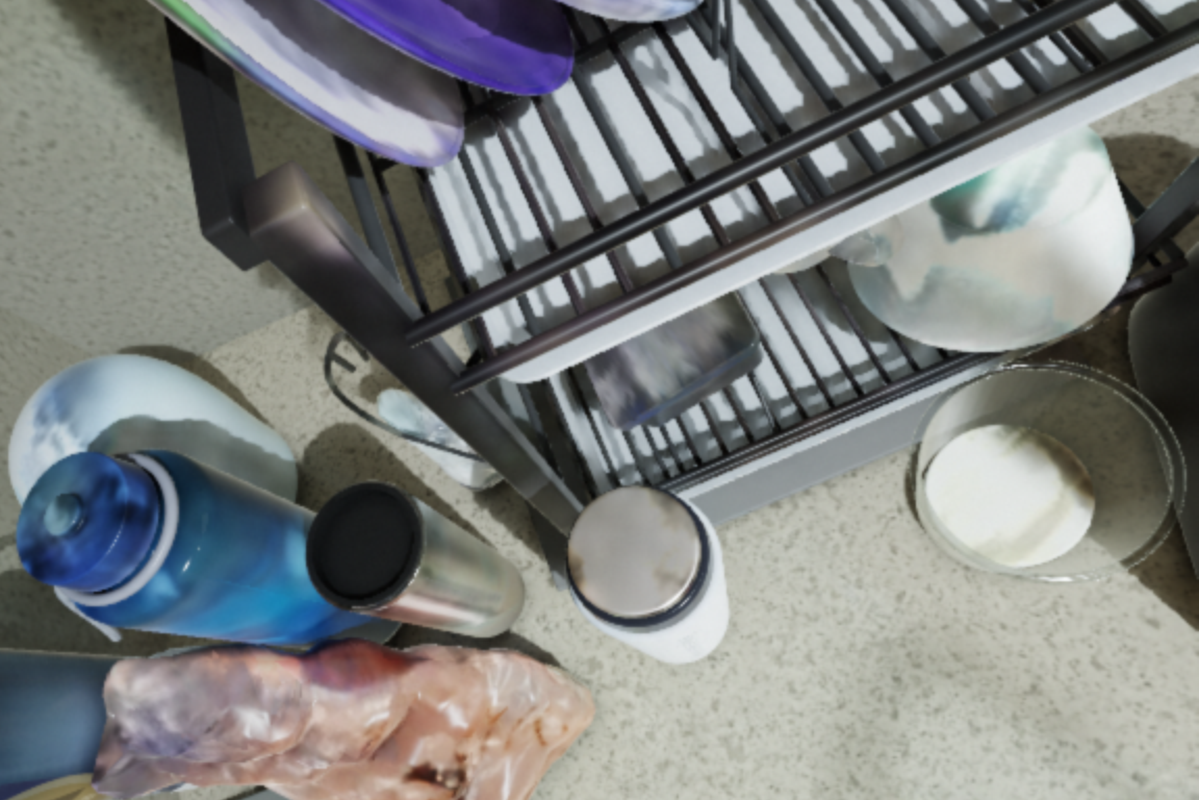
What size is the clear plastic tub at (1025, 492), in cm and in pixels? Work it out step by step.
True size ≈ 13.4 cm
Edges: (1048, 360), (1048, 584)
Apparent size = 584 - 360 = 224 px
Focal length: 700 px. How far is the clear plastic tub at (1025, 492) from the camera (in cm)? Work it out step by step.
Depth = focal length × true size / apparent size = 700 × 13.4 / 224 = 41.9 cm
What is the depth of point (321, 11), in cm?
24.1
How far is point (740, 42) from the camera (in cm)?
28.6
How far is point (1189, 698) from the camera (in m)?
0.408
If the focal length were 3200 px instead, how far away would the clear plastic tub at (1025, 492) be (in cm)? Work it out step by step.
Depth = focal length × true size / apparent size = 3200 × 13.4 / 224 = 191.4 cm
